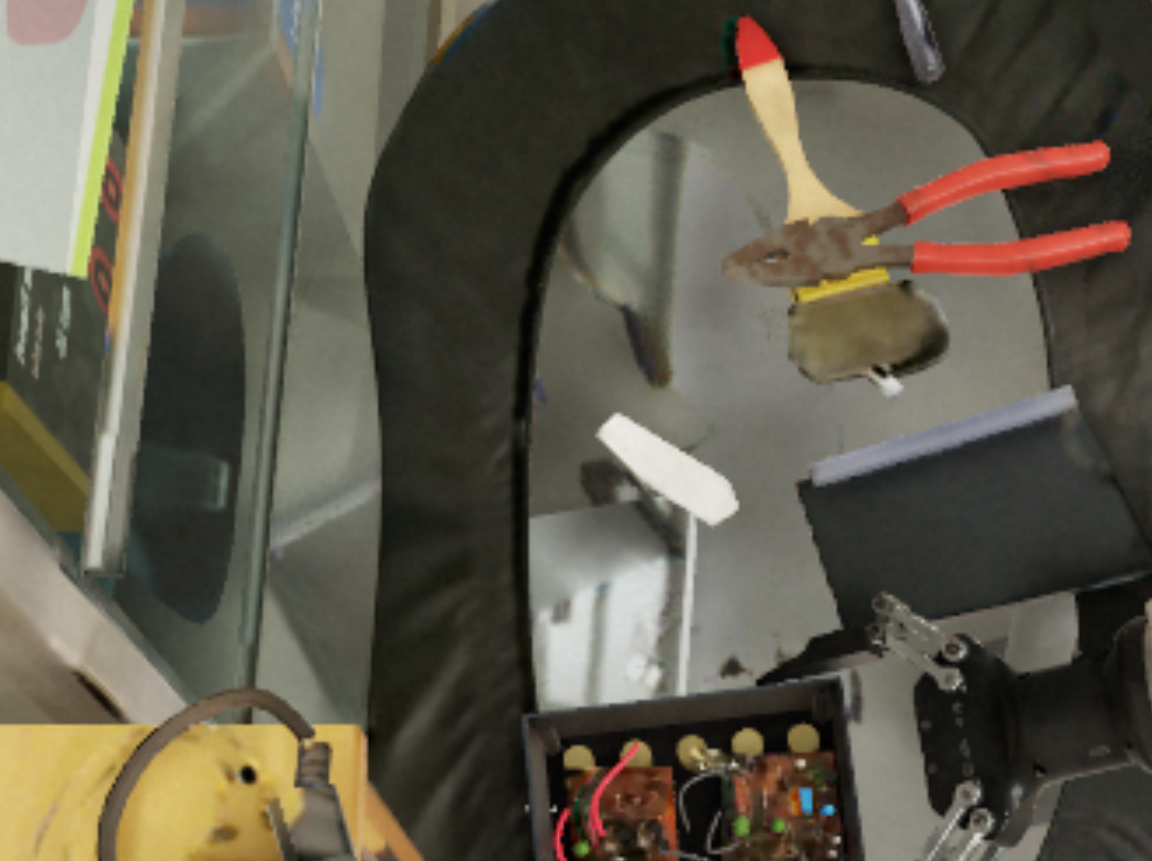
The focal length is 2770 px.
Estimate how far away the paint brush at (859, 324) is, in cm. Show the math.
Real size ≈ 7.4 cm
Opposite edges: (791, 329), (945, 320)
Size in the image = √((945 - 791)² + (329 - 320)²) = 154 px
Depth = focal length × real size / size in the image = 2770 × 7.4 / 154 = 133.1 cm
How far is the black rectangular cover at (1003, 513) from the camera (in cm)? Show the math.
Real size ≈ 14.3 cm
Opposite edges: (823, 569), (1116, 479)
Size in the image = √((1116 - 823)² + (569 - 479)²) = 307 px
Depth = focal length × real size / size in the image = 2770 × 14.3 / 307 = 129.0 cm
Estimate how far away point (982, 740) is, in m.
1.20
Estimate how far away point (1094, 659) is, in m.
1.17
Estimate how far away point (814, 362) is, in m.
1.35
